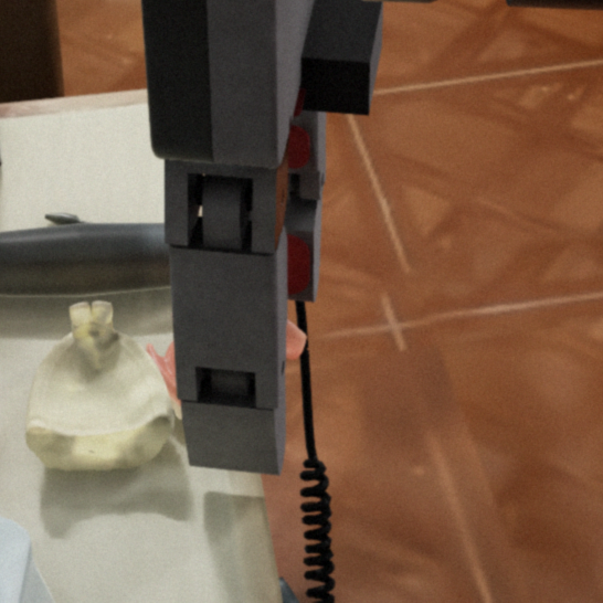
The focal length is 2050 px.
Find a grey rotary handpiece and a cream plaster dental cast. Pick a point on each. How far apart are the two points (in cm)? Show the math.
Grey rotary handpiece: pixel (97, 245), depth ~ 84.3 cm
Cream plaster dental cast: pixel (124, 415), depth ~ 77.8 cm
Offset in the image plane ~ 6.7 cm
Depth offset = 84.3 - 77.8 = 6.5 cm
Total distance = sqrt(offset in the image plane**2 + depth offset**2) = sqrt(6.7**2 + 6.5**2) = 9.3 cm
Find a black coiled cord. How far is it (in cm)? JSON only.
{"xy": [307, 476], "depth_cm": 89.9}
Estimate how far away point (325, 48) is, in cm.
68.1
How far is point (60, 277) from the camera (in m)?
0.844
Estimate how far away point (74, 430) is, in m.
0.775
